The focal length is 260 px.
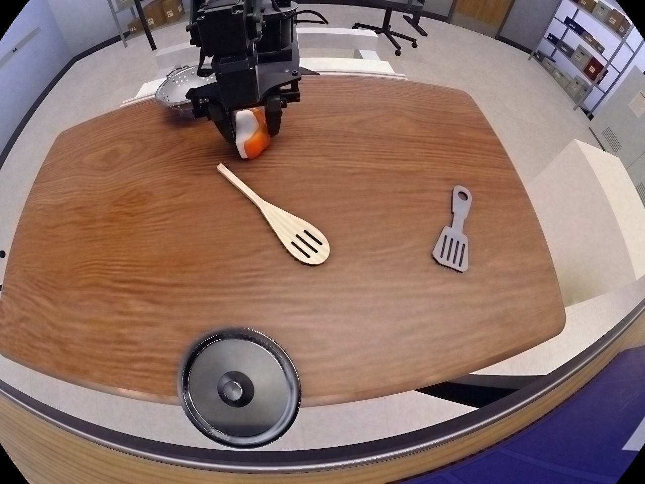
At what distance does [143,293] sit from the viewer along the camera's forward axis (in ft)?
0.627

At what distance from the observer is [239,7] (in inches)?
4.17

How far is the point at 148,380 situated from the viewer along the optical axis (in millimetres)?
162

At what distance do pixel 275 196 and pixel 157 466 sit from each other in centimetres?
22.1

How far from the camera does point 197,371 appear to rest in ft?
0.558

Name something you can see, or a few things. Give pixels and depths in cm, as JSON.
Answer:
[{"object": "gray slotted spatula", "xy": [456, 227], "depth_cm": 23.1}, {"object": "round pot lid", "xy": [237, 404], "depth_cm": 16.1}, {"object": "wooden slotted spoon", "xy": [276, 217], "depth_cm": 22.1}]

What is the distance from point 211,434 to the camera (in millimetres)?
148

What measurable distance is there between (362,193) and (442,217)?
3.28 inches

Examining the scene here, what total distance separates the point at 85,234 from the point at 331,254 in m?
0.272

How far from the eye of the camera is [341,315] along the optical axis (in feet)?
0.646

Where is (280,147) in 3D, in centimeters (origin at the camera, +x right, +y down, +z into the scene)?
(-4.4, -9.9, 26.1)

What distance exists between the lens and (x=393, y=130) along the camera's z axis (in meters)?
0.283

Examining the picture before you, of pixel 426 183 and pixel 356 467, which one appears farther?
pixel 426 183

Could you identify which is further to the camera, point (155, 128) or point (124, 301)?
point (155, 128)

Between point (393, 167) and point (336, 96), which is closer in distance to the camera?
point (393, 167)

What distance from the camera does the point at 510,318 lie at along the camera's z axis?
0.656 ft

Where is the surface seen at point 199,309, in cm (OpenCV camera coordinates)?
(-9.9, 5.5, 19.1)

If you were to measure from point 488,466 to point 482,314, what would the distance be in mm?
162
